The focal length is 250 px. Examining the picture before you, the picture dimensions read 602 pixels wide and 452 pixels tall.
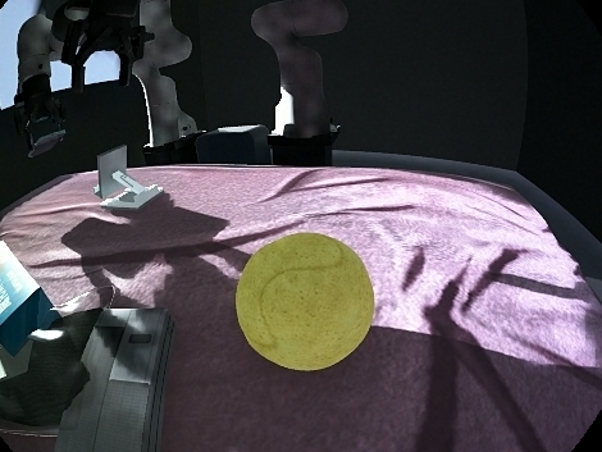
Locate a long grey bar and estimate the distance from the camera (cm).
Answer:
[130,346], 10.7 cm

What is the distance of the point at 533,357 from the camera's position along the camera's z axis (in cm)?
9.9

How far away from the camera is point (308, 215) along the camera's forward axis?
0.275 m

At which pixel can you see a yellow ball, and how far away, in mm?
(288, 301), 88 mm

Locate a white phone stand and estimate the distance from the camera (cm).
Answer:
(108, 182), 32.1 cm

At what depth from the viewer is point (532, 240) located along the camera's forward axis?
0.688 ft

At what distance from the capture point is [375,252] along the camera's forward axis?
21.1cm

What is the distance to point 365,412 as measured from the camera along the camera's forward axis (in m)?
0.097

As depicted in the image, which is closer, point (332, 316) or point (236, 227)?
point (332, 316)

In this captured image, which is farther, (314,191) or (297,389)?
(314,191)

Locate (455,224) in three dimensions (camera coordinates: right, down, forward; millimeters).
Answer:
(173, -1, 243)

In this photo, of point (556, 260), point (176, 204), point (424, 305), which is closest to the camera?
point (424, 305)

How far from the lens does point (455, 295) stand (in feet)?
0.523

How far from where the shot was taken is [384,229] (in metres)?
0.243

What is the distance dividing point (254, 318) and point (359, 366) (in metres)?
0.072

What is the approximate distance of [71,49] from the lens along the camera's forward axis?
0.154 metres

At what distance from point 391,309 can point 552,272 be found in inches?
8.05

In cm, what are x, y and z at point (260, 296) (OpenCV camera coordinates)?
(-1.6, 2.8, 9.4)

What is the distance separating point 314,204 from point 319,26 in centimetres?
48.5

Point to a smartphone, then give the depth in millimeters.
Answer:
(60, 133), 321 millimeters

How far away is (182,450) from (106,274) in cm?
18.3
